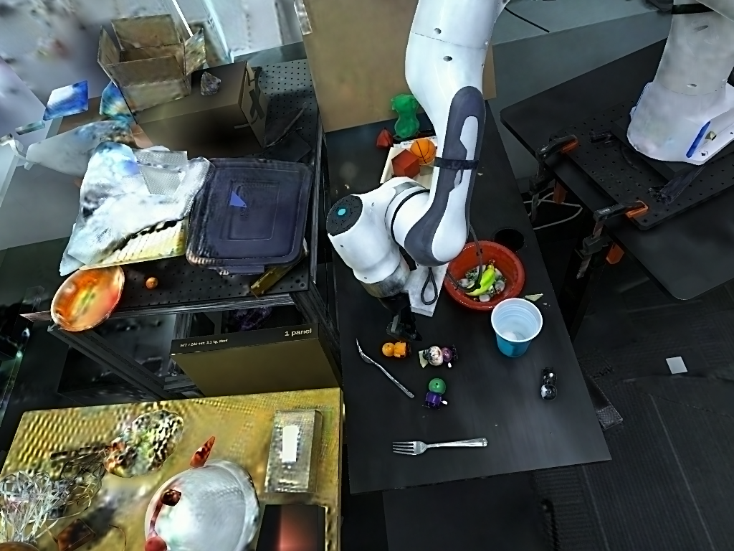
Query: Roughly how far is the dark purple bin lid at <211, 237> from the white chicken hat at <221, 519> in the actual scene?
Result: Going straight from the dark purple bin lid at <211, 237> to the white chicken hat at <221, 519> covers 0.61 m.
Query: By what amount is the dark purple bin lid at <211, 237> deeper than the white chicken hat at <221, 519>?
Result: Measured from the camera, the dark purple bin lid at <211, 237> sits behind the white chicken hat at <221, 519> by 0.34 m.
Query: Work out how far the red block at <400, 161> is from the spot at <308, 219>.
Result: distance from the red block at <400, 161> to the spot at <308, 219> is roughly 0.27 m
